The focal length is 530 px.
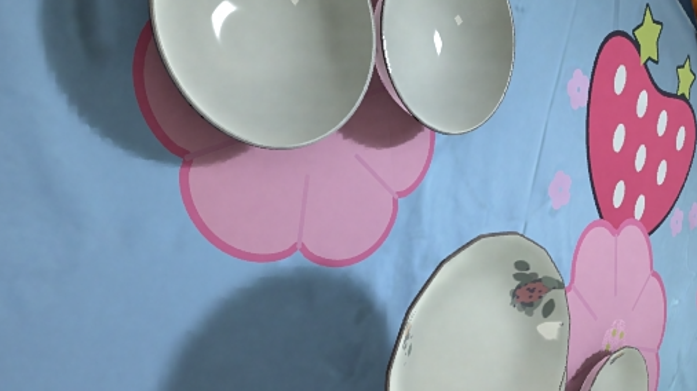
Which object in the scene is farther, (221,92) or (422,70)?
(422,70)

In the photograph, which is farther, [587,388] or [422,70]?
[587,388]

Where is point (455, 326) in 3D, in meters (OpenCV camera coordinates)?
(0.046, 0.056, 0.221)

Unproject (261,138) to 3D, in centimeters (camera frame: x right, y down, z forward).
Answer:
(-3.3, -2.2, 20.7)

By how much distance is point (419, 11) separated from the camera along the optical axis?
0.276m

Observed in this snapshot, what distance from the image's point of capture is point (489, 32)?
28.3 cm

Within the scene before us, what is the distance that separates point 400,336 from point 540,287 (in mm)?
92

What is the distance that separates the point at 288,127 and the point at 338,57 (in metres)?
0.040

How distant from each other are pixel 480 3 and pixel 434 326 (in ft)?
0.561

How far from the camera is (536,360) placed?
0.809 ft

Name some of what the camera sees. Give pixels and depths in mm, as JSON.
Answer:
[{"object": "white bowl", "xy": [305, 66], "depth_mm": 237}]

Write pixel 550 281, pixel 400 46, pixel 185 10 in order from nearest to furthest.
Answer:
pixel 185 10 → pixel 550 281 → pixel 400 46

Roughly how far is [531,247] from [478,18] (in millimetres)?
131

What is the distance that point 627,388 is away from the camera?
45.2cm

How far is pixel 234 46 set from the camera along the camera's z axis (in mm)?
224

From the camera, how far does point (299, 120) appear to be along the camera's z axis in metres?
0.225

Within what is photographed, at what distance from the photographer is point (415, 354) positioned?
208 mm

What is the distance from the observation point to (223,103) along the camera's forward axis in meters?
0.215
